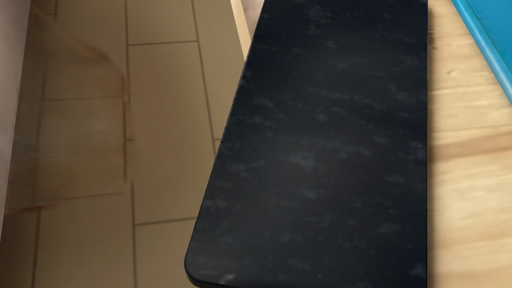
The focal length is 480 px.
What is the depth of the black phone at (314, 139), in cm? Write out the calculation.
Actual size ≈ 7.4 cm
Endpoints: (225, 123), (428, 160)
Size in pixels = sqrt((428 - 225)^2 + (160 - 123)^2) = 206 px
Distance from the camera = focal length * actual size / size in pixels = 480 * 7.4 / 206 = 17.2 cm
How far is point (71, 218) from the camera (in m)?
1.076
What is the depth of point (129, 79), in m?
1.321
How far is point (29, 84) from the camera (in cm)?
128.1
